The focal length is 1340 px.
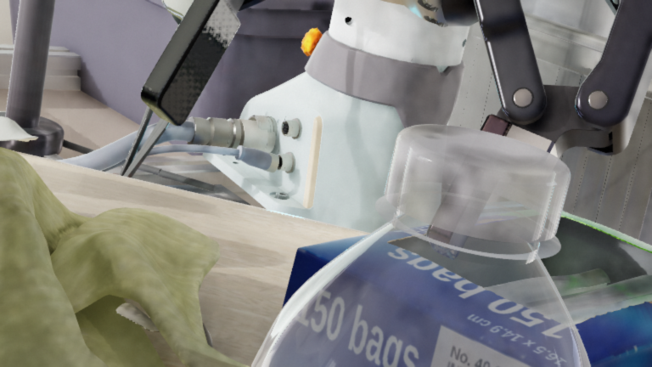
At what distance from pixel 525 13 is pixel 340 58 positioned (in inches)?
33.10

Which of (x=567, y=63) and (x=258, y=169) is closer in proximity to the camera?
(x=258, y=169)

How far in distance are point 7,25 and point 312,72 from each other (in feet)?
2.497

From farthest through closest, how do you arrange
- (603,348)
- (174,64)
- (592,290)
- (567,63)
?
1. (567,63)
2. (592,290)
3. (603,348)
4. (174,64)

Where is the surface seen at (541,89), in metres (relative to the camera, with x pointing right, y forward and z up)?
(0.056, 0.351, 0.025)

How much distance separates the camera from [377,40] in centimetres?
103.6

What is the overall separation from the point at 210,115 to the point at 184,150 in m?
0.259

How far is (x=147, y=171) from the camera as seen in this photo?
3.643 feet

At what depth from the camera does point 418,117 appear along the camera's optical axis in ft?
3.454

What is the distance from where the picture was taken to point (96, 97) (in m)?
1.463

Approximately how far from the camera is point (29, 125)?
1118 mm

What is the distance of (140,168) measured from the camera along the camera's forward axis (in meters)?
1.112

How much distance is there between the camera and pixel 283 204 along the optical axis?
106.3cm

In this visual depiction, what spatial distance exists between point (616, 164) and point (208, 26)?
1.404 meters

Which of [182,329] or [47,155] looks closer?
[182,329]

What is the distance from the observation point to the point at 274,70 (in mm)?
1319

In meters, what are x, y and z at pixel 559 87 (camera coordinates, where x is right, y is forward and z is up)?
(0.062, 0.355, 0.026)

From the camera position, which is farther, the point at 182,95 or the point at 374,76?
the point at 374,76

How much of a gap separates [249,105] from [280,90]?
0.139ft

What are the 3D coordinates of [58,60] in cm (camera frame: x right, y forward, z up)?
(-29.1, 145.6, 13.3)

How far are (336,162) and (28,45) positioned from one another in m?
0.273

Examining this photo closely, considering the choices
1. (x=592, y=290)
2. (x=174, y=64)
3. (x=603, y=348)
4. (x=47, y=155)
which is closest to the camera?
(x=174, y=64)

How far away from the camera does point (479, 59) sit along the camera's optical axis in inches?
75.43
